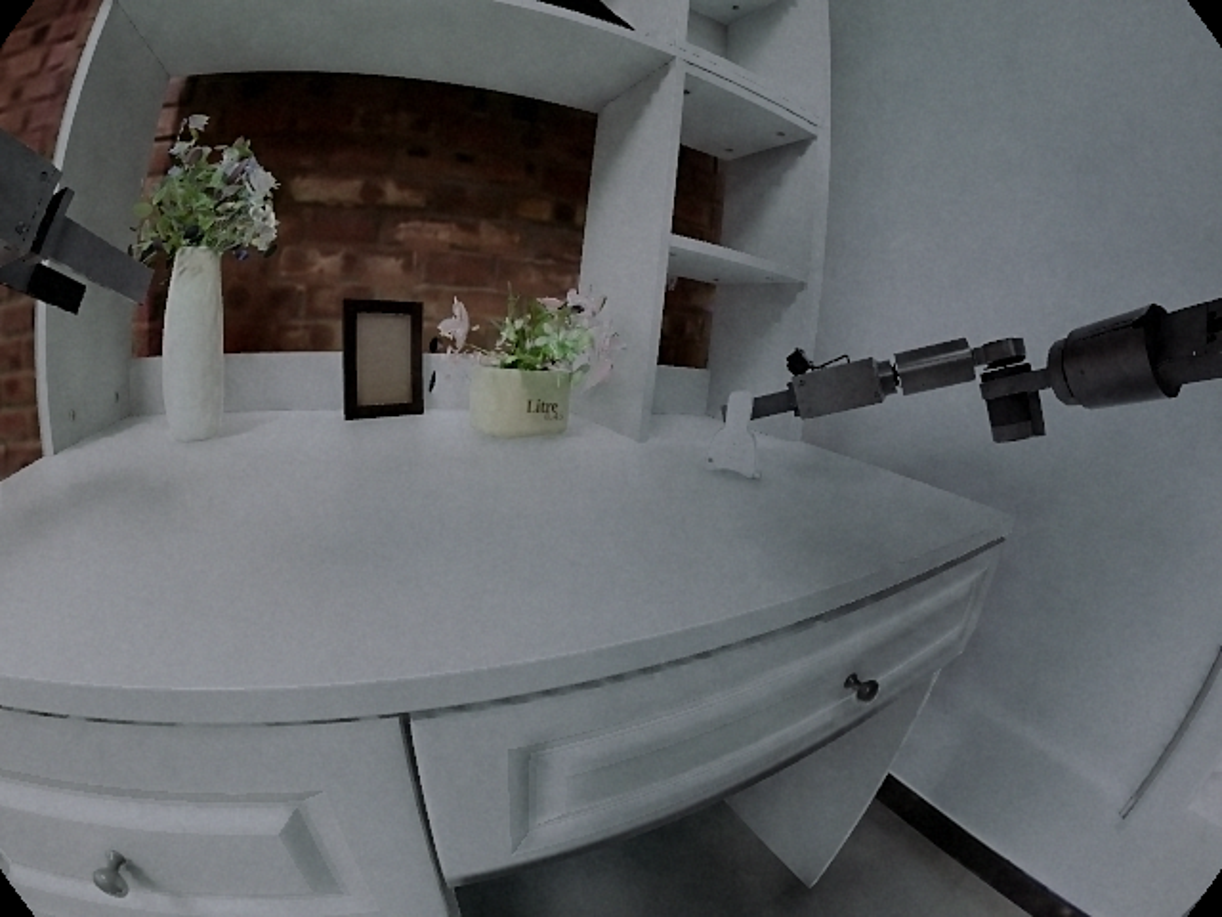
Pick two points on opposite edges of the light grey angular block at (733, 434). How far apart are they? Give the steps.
True span ≈ 7.8 cm
Endpoints: (733, 392), (733, 469)
Span in pixels = 469 - 392 = 77 px
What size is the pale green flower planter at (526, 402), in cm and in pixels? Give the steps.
True span ≈ 11.9 cm
Endpoints: (469, 400), (570, 404)
Span in pixels = √((570 - 469)² + (404 - 400)²) = 101 px
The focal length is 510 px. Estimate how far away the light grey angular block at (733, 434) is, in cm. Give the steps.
Depth = focal length · true span / span in pixels = 510 · 7.8 / 77 = 51.7 cm
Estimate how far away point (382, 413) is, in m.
0.61
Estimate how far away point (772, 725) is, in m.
0.29
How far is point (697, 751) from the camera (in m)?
0.26
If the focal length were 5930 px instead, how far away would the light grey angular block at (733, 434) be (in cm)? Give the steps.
Depth = focal length · true span / span in pixels = 5930 · 7.8 / 77 = 600.7 cm
